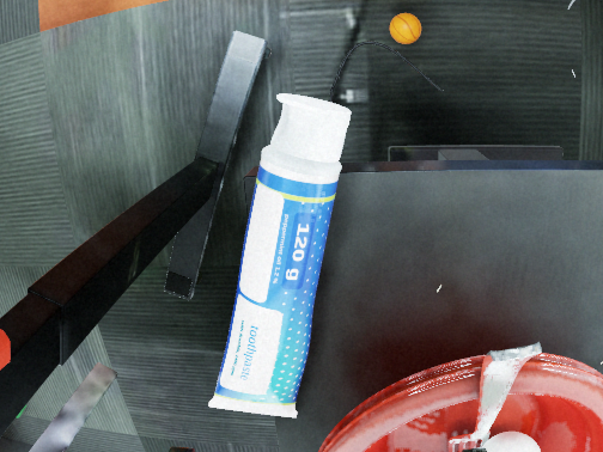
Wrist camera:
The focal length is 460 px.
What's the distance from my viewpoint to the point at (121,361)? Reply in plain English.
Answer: About 48.1 inches.
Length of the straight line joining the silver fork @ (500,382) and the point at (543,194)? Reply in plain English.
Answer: I'd say 3.8 inches.
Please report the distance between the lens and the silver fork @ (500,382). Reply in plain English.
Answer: Roughly 6.1 inches.
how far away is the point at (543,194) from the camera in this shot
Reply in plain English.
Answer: The depth is 7.9 inches.
